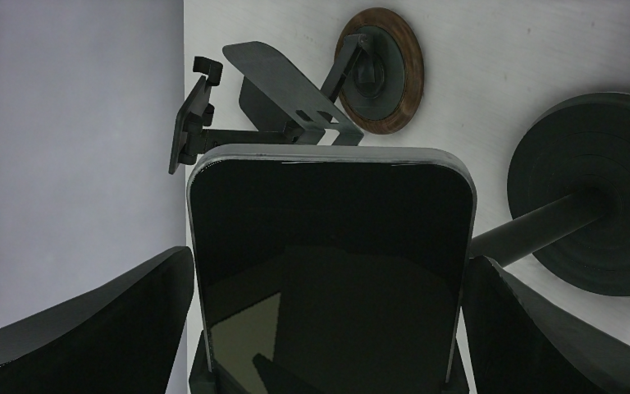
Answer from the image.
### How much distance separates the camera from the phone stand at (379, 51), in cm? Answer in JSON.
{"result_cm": 40}

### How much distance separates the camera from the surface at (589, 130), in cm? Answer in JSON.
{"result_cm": 28}

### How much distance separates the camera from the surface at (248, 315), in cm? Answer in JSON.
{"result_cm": 15}

